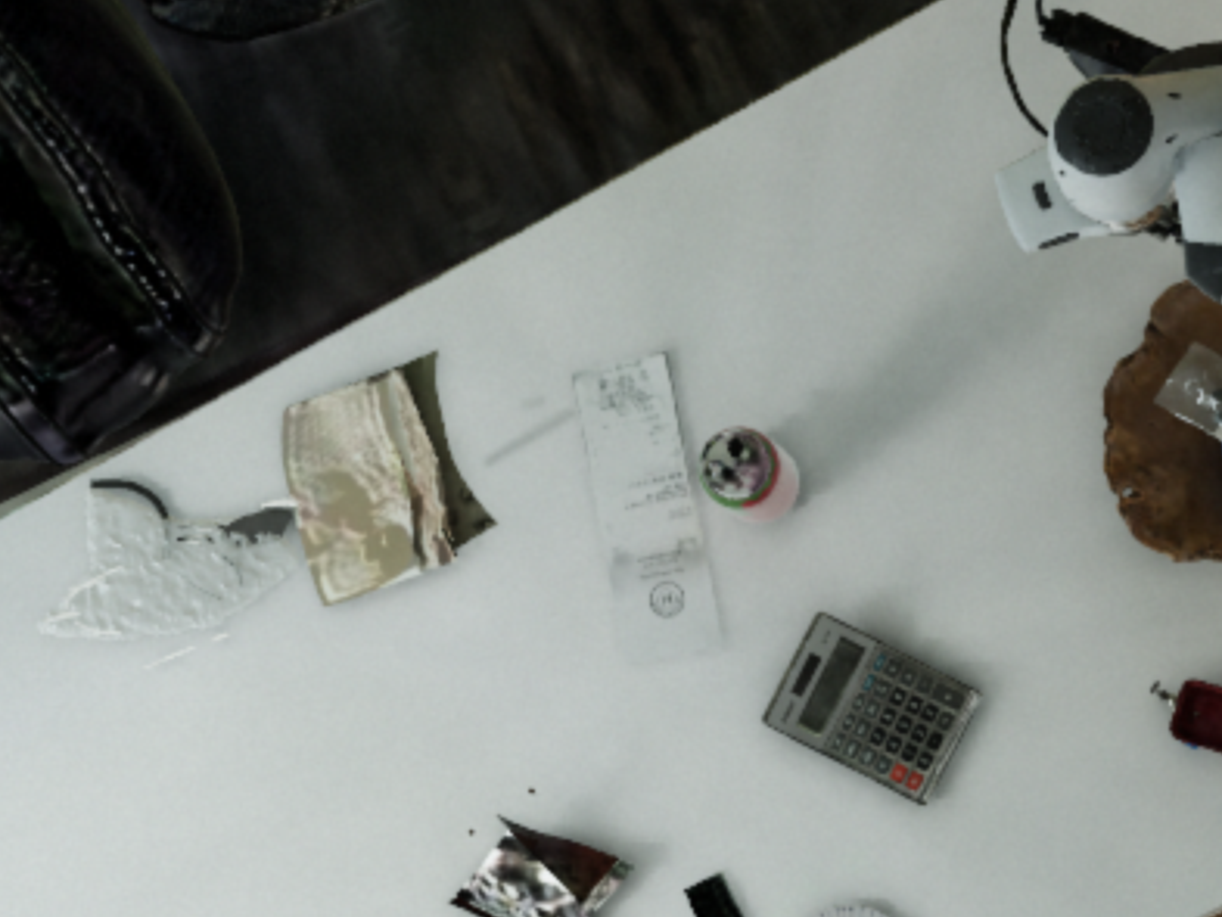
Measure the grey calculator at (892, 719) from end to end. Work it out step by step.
True size ≈ 14.8 cm
Edges: (787, 665), (953, 750)
Size in the image = √((953 - 787)² + (750 - 665)²) = 186 px
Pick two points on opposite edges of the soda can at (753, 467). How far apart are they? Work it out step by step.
True size ≈ 6.3 cm
Edges: (723, 506), (774, 443)
Size in the image = √((774 - 723)² + (506 - 443)²) = 81 px
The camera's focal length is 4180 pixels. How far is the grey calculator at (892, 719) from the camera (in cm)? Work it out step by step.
Distance = focal length · true size / size in the image = 4180 · 14.8 / 186 = 332.6 cm
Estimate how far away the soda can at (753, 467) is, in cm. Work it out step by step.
Distance = focal length · true size / size in the image = 4180 · 6.3 / 81 = 325.1 cm
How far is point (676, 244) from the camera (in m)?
3.435
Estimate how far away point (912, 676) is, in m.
3.330
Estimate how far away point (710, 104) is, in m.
3.660
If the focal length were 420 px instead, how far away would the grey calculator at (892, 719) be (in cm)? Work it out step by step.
Distance = focal length · true size / size in the image = 420 · 14.8 / 186 = 33.4 cm
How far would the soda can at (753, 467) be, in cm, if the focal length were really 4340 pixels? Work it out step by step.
Distance = focal length · true size / size in the image = 4340 · 6.3 / 81 = 337.6 cm
